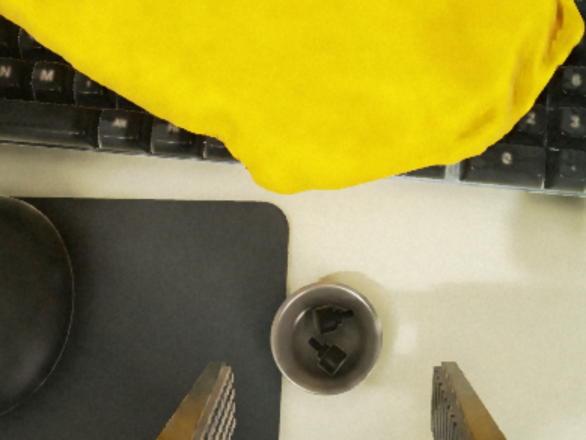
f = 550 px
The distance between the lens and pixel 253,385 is 8.9 in.
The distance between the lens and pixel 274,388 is 8.9 in.
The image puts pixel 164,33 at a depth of 8.6 in.
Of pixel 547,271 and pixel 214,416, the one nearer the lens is pixel 214,416.
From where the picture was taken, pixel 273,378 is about 8.9 in away.
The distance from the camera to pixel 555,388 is 8.6 in.
